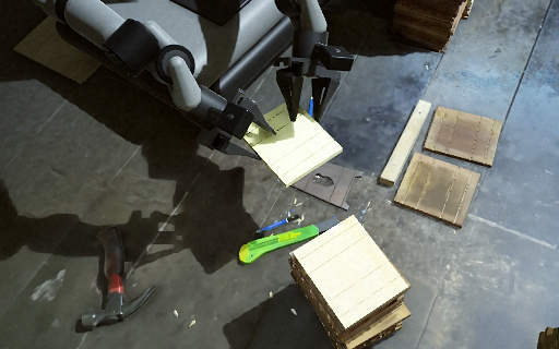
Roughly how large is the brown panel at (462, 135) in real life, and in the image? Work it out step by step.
True size ~ 13.6 cm
Edge pixels: (430, 128), (496, 144)
Size in the image = sqrt((496 - 430)**2 + (144 - 128)**2) = 68 px
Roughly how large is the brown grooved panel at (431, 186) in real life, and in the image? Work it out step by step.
True size ~ 13.5 cm
Edge pixels: (404, 177), (471, 201)
Size in the image = sqrt((471 - 404)**2 + (201 - 177)**2) = 71 px
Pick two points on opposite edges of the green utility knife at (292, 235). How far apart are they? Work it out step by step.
True size ~ 19.8 cm
Edge pixels: (239, 257), (335, 218)
Size in the image = sqrt((335 - 239)**2 + (257 - 218)**2) = 104 px
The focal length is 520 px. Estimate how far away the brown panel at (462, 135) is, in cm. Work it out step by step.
Distance = focal length * true size / size in the image = 520 * 13.6 / 68 = 104.0 cm
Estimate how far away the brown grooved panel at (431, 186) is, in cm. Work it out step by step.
Distance = focal length * true size / size in the image = 520 * 13.5 / 71 = 98.9 cm
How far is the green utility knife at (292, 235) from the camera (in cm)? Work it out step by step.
Distance = focal length * true size / size in the image = 520 * 19.8 / 104 = 99.0 cm
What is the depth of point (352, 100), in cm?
116.5
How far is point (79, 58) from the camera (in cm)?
130.0
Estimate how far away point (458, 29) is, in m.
1.259
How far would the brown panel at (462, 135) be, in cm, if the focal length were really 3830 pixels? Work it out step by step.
Distance = focal length * true size / size in the image = 3830 * 13.6 / 68 = 766.0 cm
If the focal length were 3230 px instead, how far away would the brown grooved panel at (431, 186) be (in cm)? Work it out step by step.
Distance = focal length * true size / size in the image = 3230 * 13.5 / 71 = 614.2 cm
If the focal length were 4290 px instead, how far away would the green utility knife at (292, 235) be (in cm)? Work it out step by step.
Distance = focal length * true size / size in the image = 4290 * 19.8 / 104 = 816.8 cm
